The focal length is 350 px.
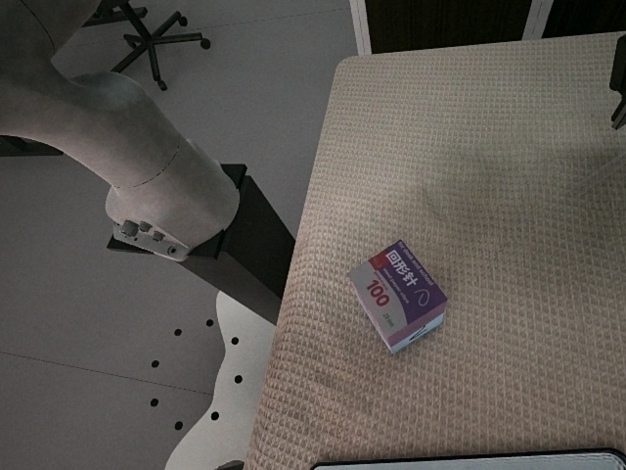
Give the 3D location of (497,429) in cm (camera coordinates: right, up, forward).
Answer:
(18.6, -19.5, 35.0)

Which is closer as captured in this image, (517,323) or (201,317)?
(517,323)

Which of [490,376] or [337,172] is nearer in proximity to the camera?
[490,376]

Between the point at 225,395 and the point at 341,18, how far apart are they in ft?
6.277

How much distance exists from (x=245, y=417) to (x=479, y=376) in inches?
32.76

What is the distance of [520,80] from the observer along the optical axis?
536 mm

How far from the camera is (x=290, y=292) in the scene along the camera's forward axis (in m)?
0.477

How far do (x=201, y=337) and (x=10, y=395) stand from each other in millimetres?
795

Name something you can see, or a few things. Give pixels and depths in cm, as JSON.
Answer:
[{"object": "purple box", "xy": [380, 286], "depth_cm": 33.2}, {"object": "clear thin tube", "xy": [582, 185], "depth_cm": 42.4}]

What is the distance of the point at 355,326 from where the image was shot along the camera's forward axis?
0.434 meters

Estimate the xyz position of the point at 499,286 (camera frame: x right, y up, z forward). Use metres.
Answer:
(0.220, -0.061, 0.410)

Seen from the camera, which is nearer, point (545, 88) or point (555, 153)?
point (555, 153)

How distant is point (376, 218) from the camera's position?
494 mm

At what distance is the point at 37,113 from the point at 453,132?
1.638 ft

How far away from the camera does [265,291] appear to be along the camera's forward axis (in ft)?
2.336

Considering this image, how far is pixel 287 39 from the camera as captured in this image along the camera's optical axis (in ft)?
6.427

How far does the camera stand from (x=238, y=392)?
105.7 centimetres

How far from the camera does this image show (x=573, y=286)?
0.389 metres
